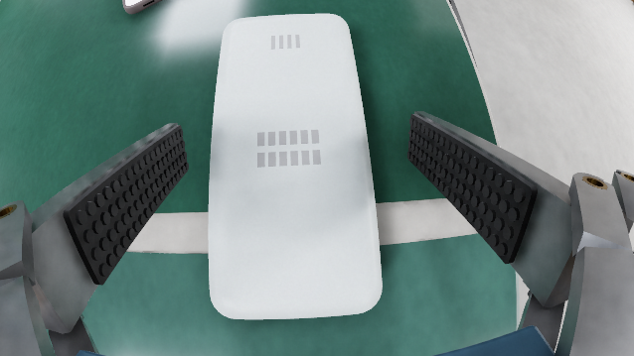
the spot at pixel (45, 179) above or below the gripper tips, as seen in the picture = below
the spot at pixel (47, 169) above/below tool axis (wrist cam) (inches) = 0.7 down
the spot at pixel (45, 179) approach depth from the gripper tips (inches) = 0.3
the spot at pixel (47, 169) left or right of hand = left
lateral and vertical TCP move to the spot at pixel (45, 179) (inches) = 6.7 to the left, 1.0 down
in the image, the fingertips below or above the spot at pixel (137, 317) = above
